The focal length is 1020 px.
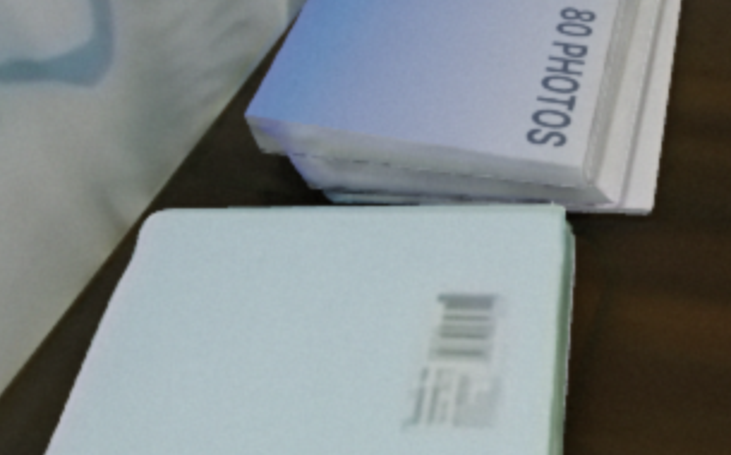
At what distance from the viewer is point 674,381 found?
0.296m

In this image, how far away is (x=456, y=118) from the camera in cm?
36.4

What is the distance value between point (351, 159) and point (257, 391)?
100mm

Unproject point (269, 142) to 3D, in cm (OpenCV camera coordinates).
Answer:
(-3.3, -3.0, 37.7)

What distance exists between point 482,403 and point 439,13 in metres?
0.179

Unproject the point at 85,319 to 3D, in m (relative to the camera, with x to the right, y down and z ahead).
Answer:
(-0.097, 0.033, 0.374)

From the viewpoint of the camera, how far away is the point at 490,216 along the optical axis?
341 mm

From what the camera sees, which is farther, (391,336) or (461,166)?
(461,166)

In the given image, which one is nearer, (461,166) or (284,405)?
(284,405)

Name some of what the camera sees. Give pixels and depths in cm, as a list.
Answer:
- blue small photo album (449, 63): 38.5 cm

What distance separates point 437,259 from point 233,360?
0.071 metres

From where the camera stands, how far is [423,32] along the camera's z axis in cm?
39.9

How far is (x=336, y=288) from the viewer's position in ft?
1.088

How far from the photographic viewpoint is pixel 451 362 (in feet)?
0.986

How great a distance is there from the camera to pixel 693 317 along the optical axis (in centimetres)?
31.2

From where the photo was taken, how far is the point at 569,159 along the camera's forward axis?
34.6 cm
